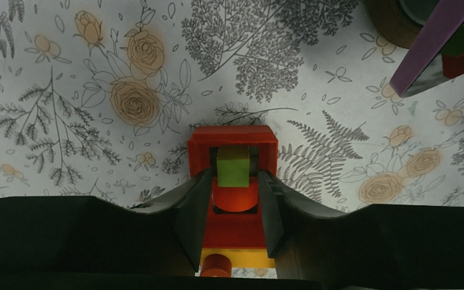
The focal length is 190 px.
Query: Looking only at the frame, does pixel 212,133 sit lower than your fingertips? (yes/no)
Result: No.
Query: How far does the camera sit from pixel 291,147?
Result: Maybe 167 millimetres.
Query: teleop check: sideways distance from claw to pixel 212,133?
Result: Maybe 17 millimetres to the left.
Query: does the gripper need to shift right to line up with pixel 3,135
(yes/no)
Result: no
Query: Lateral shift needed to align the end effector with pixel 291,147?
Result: About 49 millimetres to the right, I think.
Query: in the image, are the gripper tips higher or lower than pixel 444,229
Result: The gripper tips are higher in the image.
